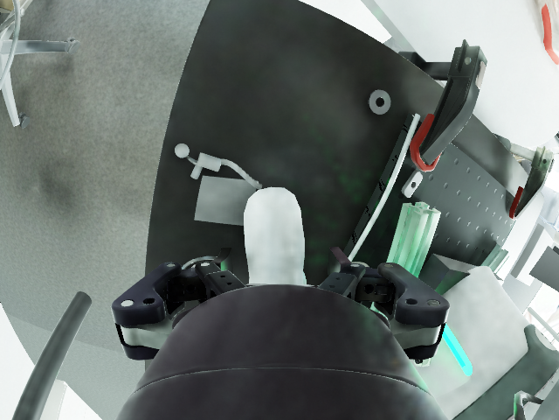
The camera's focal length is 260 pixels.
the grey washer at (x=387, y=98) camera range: 6.8 inches.
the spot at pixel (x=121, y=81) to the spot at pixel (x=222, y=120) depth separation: 23.1 inches.
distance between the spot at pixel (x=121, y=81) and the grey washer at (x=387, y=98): 37.8 inches.
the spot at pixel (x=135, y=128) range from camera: 32.8 inches.
